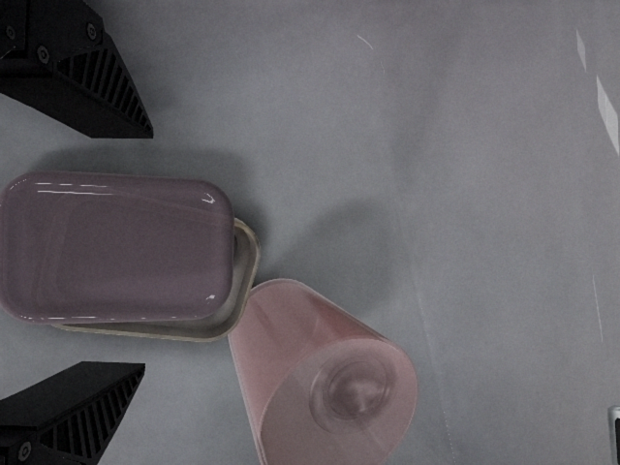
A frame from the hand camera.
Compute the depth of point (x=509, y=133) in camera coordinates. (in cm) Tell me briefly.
Close to 20.1 centimeters.
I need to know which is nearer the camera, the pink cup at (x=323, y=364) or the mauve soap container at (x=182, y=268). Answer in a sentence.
The mauve soap container is nearer the lens.
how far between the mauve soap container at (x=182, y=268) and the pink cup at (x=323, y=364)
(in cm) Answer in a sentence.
It comes to 11.5 centimeters.
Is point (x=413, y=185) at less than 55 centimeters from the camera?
Yes
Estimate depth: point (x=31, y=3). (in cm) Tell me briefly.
Somewhere near 11.1 centimeters.
